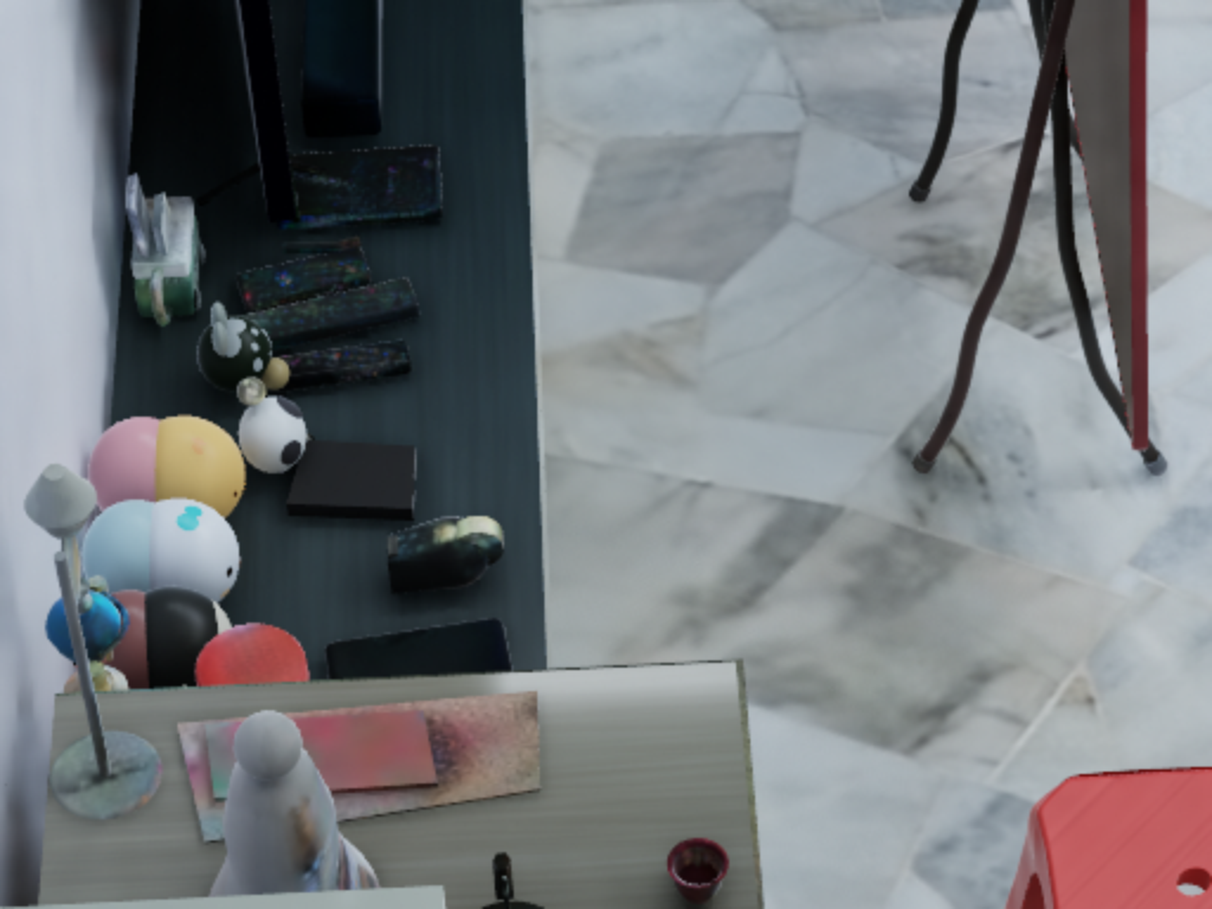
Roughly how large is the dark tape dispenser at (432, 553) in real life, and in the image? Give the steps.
Physical size ≈ 11.2 cm
Edges: (388, 558), (504, 547)
Size in pixels = sqrt((504 - 388)^2 + (558 - 547)^2) = 117 px
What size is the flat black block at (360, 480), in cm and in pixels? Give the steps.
Physical size ≈ 12.2 cm
Edges: (293, 477), (414, 484)
Size in pixels = sqrt((414 - 293)^2 + (484 - 477)^2) = 121 px
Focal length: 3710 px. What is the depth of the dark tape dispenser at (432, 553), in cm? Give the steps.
Distance from the camera = focal length * physical size / size in pixels = 3710 * 11.2 / 117 = 355.1 cm
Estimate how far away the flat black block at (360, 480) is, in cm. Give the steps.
Distance from the camera = focal length * physical size / size in pixels = 3710 * 12.2 / 121 = 374.1 cm
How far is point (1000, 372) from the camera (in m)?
4.602
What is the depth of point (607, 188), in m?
4.852
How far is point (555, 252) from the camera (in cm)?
477.3
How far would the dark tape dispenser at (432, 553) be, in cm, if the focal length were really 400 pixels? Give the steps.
Distance from the camera = focal length * physical size / size in pixels = 400 * 11.2 / 117 = 38.3 cm
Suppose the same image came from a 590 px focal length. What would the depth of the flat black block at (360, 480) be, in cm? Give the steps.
Distance from the camera = focal length * physical size / size in pixels = 590 * 12.2 / 121 = 59.5 cm
